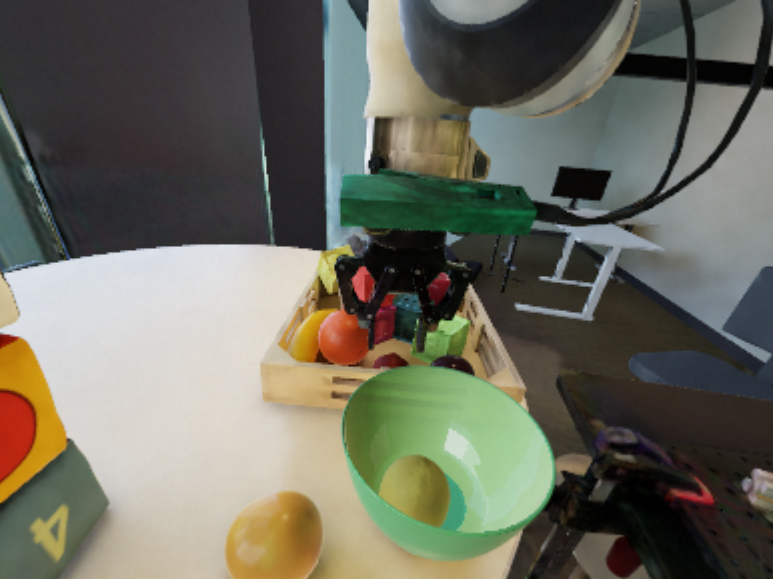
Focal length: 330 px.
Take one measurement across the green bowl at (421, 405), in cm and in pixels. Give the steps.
True size ≈ 15.0 cm
Opposite edges: (364, 381), (516, 533)
Apparent size = √((516 - 364)² + (533 - 381)²) = 215 px
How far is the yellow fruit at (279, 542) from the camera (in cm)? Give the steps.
True size ≈ 5.9 cm
Opposite edges: (226, 542), (321, 542)
Apparent size = 321 - 226 = 95 px
Distance from the camera = focal length · true size / apparent size = 330 · 5.9 / 95 = 20.5 cm
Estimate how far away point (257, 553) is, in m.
0.197
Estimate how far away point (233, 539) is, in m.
0.205
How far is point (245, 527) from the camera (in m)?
0.206
